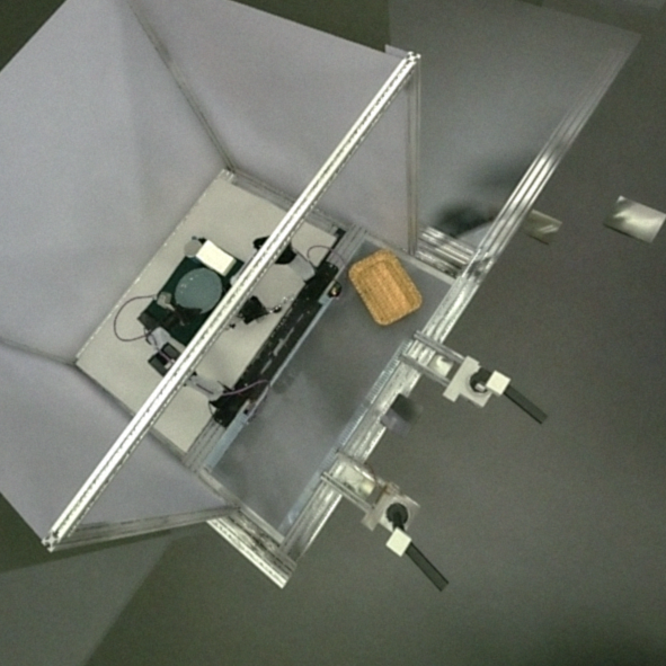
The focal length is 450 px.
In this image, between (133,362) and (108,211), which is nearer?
(108,211)

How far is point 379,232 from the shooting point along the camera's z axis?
1.94m

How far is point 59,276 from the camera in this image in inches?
70.20

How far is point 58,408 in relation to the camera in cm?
147.3

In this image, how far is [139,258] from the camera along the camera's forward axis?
6.852 ft

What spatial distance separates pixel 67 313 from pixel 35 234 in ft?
1.32

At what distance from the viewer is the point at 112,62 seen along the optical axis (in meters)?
1.53

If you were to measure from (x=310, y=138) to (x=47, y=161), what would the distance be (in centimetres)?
89.4

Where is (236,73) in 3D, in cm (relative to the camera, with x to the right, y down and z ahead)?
(-32.4, -86.5, 151.4)

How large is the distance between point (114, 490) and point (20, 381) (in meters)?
0.57

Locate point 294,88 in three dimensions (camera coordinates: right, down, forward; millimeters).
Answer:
(-117, -748, 1392)

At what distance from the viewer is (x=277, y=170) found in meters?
2.00

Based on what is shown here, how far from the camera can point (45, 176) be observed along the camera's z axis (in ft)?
5.05

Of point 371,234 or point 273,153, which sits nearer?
point 273,153

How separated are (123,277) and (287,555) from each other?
54.82 inches

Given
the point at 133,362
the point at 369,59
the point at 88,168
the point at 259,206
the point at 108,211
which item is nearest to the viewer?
the point at 369,59

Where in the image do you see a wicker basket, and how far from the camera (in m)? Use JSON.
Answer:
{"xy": [390, 280], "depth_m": 1.881}

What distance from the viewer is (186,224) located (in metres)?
2.15
